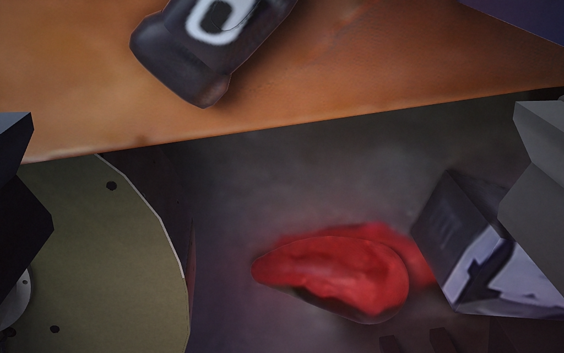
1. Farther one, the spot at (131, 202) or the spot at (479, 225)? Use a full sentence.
Seen from the camera, of the spot at (131, 202) and the spot at (479, 225) the further one is the spot at (479, 225).
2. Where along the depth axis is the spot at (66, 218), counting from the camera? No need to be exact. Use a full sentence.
Along the camera's viewing axis, the spot at (66, 218) is 0.68 metres out.
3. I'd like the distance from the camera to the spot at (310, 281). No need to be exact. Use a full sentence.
Along the camera's viewing axis, the spot at (310, 281) is 1.07 metres out.
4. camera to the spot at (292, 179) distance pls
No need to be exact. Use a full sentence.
In camera coordinates, the spot at (292, 179) has a depth of 1.08 metres.
